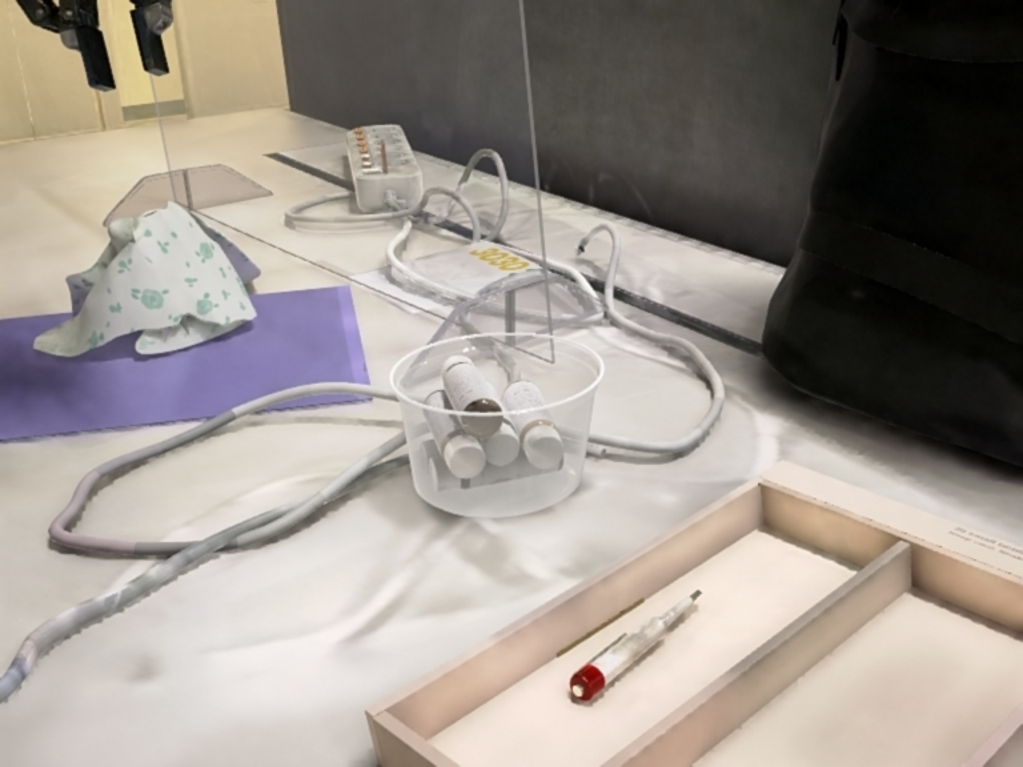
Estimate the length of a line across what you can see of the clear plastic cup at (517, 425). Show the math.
Physical size: about 10.5 cm
Edges: (403, 425), (590, 425)
Apparent size = 590 - 403 = 187 px
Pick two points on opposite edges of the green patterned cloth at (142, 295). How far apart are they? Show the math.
Physical size: about 11.2 cm
Edges: (118, 218), (160, 352)
Apparent size = sqrt((160 - 118)^2 + (352 - 218)^2) = 140 px
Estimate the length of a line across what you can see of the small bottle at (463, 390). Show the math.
Physical size: about 2.4 cm
Edges: (449, 399), (484, 379)
Apparent size = sqrt((484 - 449)^2 + (399 - 379)^2) = 40 px
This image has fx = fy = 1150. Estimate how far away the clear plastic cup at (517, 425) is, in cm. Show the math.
Depth = focal length * physical size / apparent size = 1150 * 10.5 / 187 = 64.6 cm
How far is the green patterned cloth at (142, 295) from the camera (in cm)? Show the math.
Depth = focal length * physical size / apparent size = 1150 * 11.2 / 140 = 92.0 cm
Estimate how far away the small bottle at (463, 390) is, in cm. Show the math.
Depth = focal length * physical size / apparent size = 1150 * 2.4 / 40 = 69.0 cm
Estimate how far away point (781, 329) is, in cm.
78.7
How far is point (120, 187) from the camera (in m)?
1.439
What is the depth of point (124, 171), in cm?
152.3
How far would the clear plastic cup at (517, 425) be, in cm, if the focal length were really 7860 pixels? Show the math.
Depth = focal length * physical size / apparent size = 7860 * 10.5 / 187 = 441.3 cm
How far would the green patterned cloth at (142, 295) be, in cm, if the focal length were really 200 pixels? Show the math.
Depth = focal length * physical size / apparent size = 200 * 11.2 / 140 = 16.0 cm
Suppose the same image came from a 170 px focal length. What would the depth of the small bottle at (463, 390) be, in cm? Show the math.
Depth = focal length * physical size / apparent size = 170 * 2.4 / 40 = 10.2 cm
